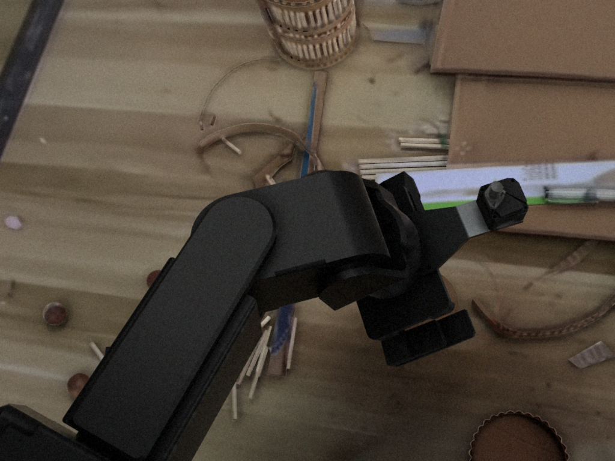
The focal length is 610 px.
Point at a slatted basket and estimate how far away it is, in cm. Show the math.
Pixel: (290, 48)
Endpoints: (278, 51), (357, 29)
Size in the image = √((357 - 278)² + (51 - 29)²) = 82 px
Actual size ≈ 9.6 cm
Depth = focal length × actual size / size in the image = 610 × 9.6 / 82 = 71.4 cm
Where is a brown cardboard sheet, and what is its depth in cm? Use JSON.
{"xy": [548, 131], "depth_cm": 60.4}
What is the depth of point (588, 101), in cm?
60.7
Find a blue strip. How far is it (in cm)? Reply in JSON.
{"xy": [278, 342], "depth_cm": 58.4}
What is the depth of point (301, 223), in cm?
35.5
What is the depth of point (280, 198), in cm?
36.2
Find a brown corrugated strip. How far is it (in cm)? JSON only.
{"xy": [578, 325], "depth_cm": 54.0}
